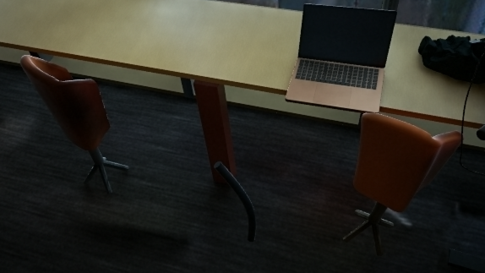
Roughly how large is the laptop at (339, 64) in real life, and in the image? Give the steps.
Physical size ≈ 37.4 cm
Edges: (331, 108), (350, 6)
Size in the image = √((350 - 331)² + (108 - 6)²) = 104 px
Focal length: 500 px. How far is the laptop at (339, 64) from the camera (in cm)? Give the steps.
Depth = focal length × physical size / size in the image = 500 × 37.4 / 104 = 179.8 cm
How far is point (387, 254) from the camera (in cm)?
217.5
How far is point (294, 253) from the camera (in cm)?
221.7
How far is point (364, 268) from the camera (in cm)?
214.7
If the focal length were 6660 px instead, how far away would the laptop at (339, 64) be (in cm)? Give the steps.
Depth = focal length × physical size / size in the image = 6660 × 37.4 / 104 = 2395.0 cm
